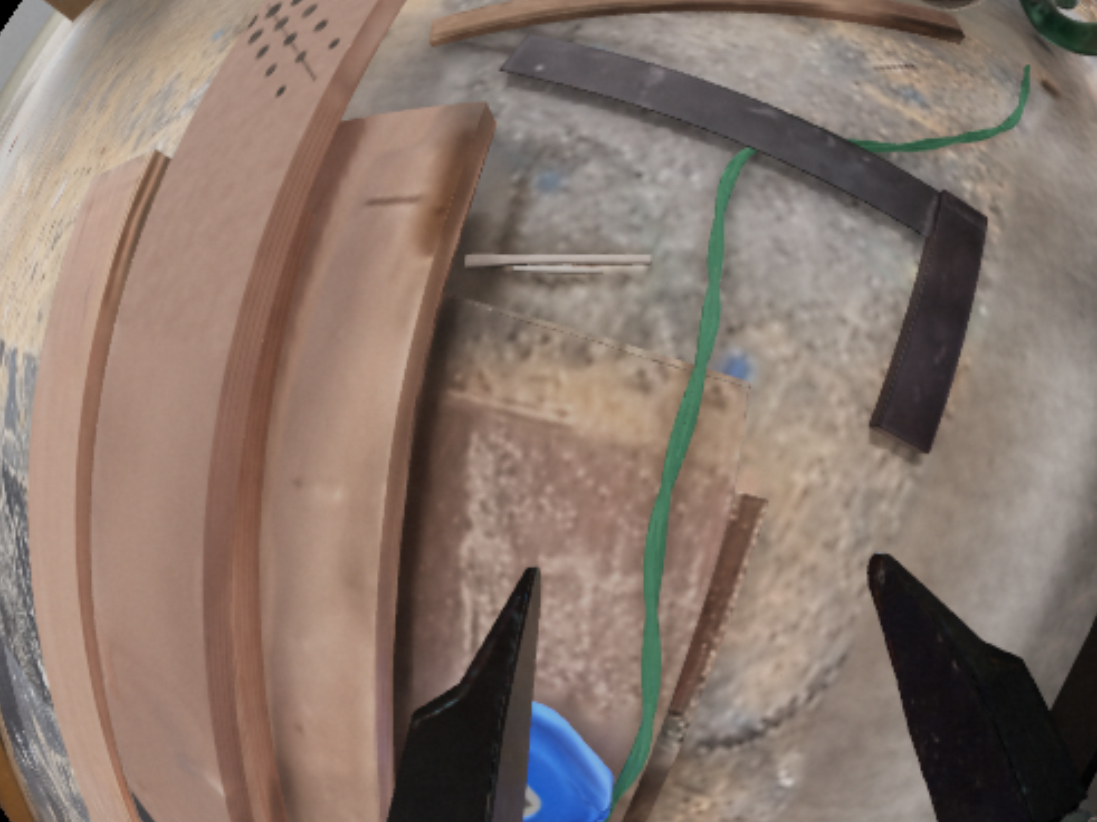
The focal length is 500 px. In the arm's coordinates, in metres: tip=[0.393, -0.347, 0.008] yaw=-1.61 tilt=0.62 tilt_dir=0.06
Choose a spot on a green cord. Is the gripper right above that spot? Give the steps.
Green cord: pixel (711, 325)
Going straight down, the gripper lands at: (678, 508)
Error right in the image ~ 0.014 m
Error up in the image ~ 0.074 m
Image right, in the arm's axes = (cos(yaw), sin(yaw)) = (cos(-1.61), sin(-1.61)) = (-0.039, -0.999)
Image up, in the arm's axes = (-sin(yaw), cos(yaw)) = (0.999, -0.039)
Move = error right * image right + error up * image up = 0.014 * (-0.039, -0.999) + 0.074 * (0.999, -0.039) = (0.073, -0.017) m
Goal = tip + move = (0.393, -0.347) + (0.073, -0.017) = (0.466, -0.364) m
Distance to move = sqrt(0.073**2 + (-0.017)**2) = 0.075 m
Lined up (within 0.02 m)? 0.075 >= 0.02, so no
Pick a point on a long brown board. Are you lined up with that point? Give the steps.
Long brown board: pixel (374, 329)
Going straight down, the gripper lands at: (678, 508)
Error right in the image ~ -0.115 m
Error up in the image ~ 0.068 m
Image right, in the arm's axes = (cos(yaw), sin(yaw)) = (cos(-1.61), sin(-1.61)) = (-0.039, -0.999)
Image up, in the arm's axes = (-sin(yaw), cos(yaw)) = (0.999, -0.039)
Move = error right * image right + error up * image up = -0.115 * (-0.039, -0.999) + 0.068 * (0.999, -0.039) = (0.072, 0.112) m
Goal = tip + move = (0.393, -0.347) + (0.072, 0.112) = (0.465, -0.235) m
Distance to move = sqrt(0.072**2 + 0.112**2) = 0.133 m
Lined up (within 0.02 m)? 0.133 >= 0.02, so no
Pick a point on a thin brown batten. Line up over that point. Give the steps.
Thin brown batten: pixel (809, 5)
Going straight down, the gripper lands at: (678, 508)
Error right in the image ~ 0.107 m
Error up in the image ~ 0.321 m
Image right, in the arm's axes = (cos(yaw), sin(yaw)) = (cos(-1.61), sin(-1.61)) = (-0.039, -0.999)
Image up, in the arm's axes = (-sin(yaw), cos(yaw)) = (0.999, -0.039)
Move = error right * image right + error up * image up = 0.107 * (-0.039, -0.999) + 0.321 * (0.999, -0.039) = (0.317, -0.119) m
Goal = tip + move = (0.393, -0.347) + (0.317, -0.119) = (0.710, -0.466) m
Distance to move = sqrt(0.317**2 + (-0.119)**2) = 0.339 m
Lined up before moving (within 0.02 m)? 0.339 >= 0.02, so no
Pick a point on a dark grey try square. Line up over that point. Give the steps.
Dark grey try square: pixel (943, 282)
Going straight down, the gripper lands at: (678, 508)
Error right in the image ~ 0.148 m
Error up in the image ~ 0.109 m
Image right, in the arm's axes = (cos(yaw), sin(yaw)) = (cos(-1.61), sin(-1.61)) = (-0.039, -0.999)
Image up, in the arm's axes = (-sin(yaw), cos(yaw)) = (0.999, -0.039)
Move = error right * image right + error up * image up = 0.148 * (-0.039, -0.999) + 0.109 * (0.999, -0.039) = (0.103, -0.152) m
Goal = tip + move = (0.393, -0.347) + (0.103, -0.152) = (0.496, -0.499) m
Distance to move = sqrt(0.103**2 + (-0.152)**2) = 0.184 m
Lined up before moving (within 0.02 m)? 0.184 >= 0.02, so no
